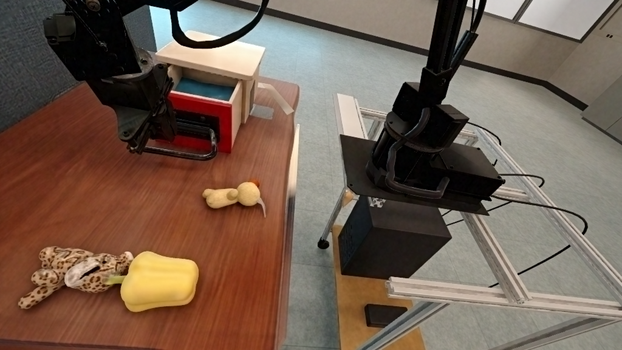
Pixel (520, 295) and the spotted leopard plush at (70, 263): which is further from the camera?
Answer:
Pixel (520, 295).
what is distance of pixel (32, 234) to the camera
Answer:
10.2 in.
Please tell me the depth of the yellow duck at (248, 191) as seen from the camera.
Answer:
12.8 in.
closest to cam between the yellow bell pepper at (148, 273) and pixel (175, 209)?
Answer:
The yellow bell pepper at (148, 273).
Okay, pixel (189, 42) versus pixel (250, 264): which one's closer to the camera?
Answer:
Pixel (189, 42).
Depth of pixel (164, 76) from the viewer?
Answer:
10.4 in.
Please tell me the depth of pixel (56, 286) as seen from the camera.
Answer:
8.8 in.
